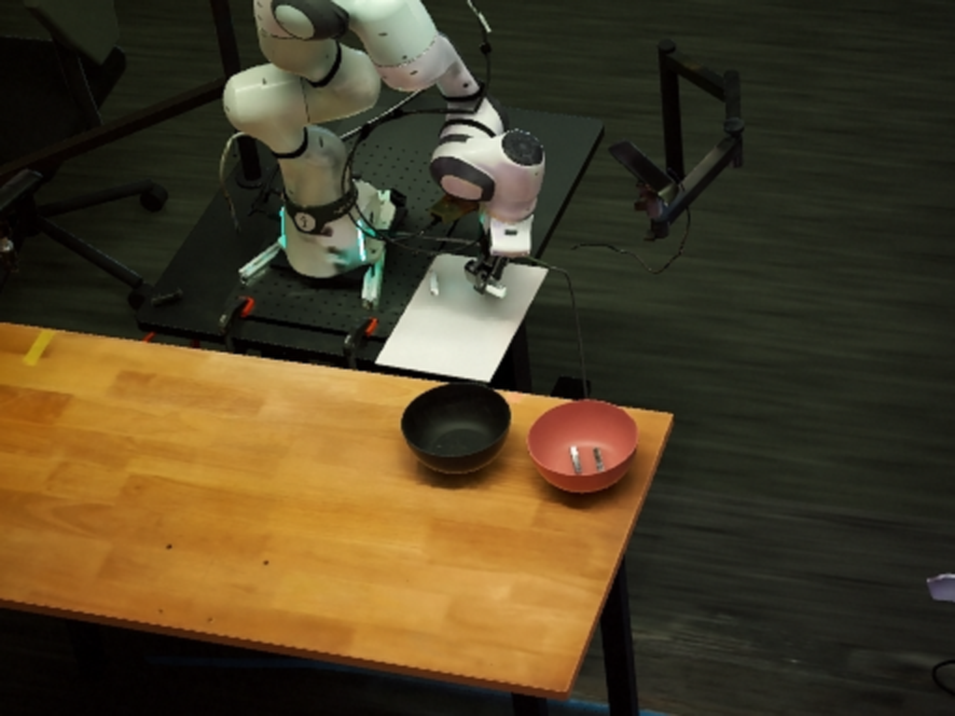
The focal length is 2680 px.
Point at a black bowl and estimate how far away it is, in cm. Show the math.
Pixel: (442, 435)
Opposite edges: (401, 427), (509, 427)
Size in pixels = 509 − 401 = 108 px
Real size ≈ 16.7 cm
Depth = focal length × real size ÷ size in pixels = 2680 × 16.7 ÷ 108 = 414.4 cm
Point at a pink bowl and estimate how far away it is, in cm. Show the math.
Pixel: (545, 450)
Opposite edges: (528, 446), (637, 446)
Size in pixels = 637 − 528 = 109 px
Real size ≈ 16.6 cm
Depth = focal length × real size ÷ size in pixels = 2680 × 16.6 ÷ 109 = 408.1 cm
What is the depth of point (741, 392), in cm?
531.0
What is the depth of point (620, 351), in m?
5.443
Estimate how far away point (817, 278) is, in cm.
555.4
